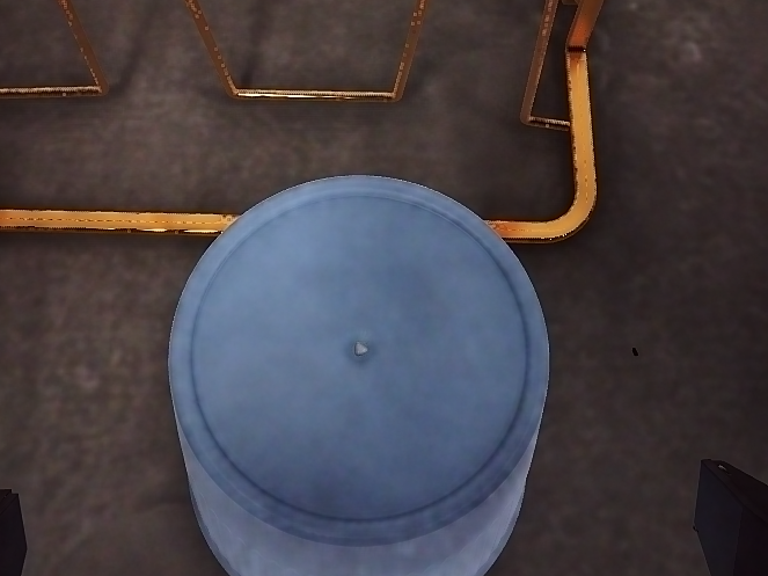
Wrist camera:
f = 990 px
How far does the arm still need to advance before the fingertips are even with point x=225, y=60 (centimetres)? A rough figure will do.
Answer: 18
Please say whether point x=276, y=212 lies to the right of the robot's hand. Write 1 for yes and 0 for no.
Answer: 0
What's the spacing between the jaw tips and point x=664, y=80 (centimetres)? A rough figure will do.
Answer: 20
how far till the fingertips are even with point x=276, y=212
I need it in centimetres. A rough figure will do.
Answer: 4
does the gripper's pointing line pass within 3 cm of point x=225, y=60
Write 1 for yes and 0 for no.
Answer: 0
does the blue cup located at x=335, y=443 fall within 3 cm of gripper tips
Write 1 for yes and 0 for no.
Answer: 1
